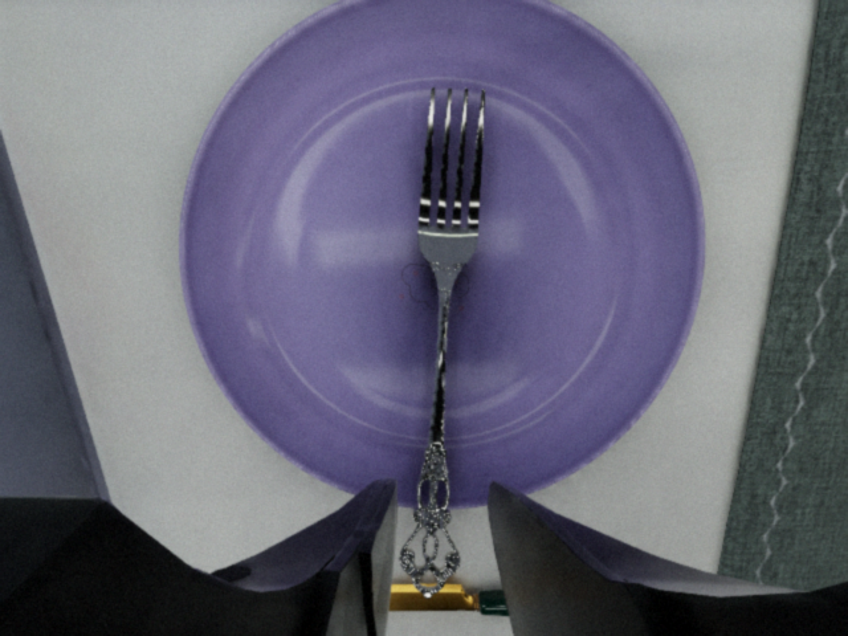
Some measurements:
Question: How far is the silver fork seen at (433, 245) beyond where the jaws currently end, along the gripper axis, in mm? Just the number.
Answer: 69

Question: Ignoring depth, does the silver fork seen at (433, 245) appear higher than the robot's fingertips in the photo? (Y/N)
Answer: Y

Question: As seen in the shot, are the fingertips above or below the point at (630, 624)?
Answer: above

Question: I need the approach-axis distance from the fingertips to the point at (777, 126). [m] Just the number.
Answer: 0.084

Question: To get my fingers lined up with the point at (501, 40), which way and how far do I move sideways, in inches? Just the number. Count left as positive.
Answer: -0.9

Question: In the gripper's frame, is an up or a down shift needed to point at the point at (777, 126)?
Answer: up

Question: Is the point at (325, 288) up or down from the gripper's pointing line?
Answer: up

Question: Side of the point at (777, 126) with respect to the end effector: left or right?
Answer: right

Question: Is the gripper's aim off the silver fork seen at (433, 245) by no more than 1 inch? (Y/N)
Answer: N

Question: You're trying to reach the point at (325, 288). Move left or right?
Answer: left

